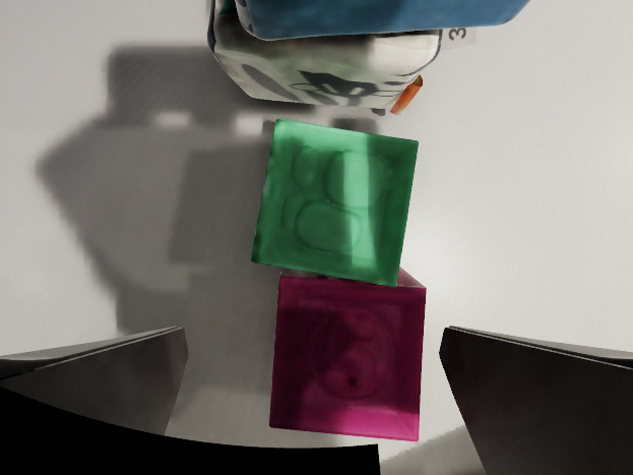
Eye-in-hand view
For the green block at (361, 218), what's the left/right correction for the gripper? Measure in centimeters. Roughly is fine.
About 2 cm right, I think.
For the pink block at (368, 345), what's the left/right correction for the gripper? Measure in centimeters. Roughly is fine.
About 2 cm right, I think.
For pixel (534, 150), what's the left/right correction for the gripper? Measure in centimeters. Roughly is fine.
About 11 cm right, I think.
For pixel (480, 178), what's the left/right correction for the gripper? Measure in centimeters. Roughly is fine.
About 8 cm right, I think.
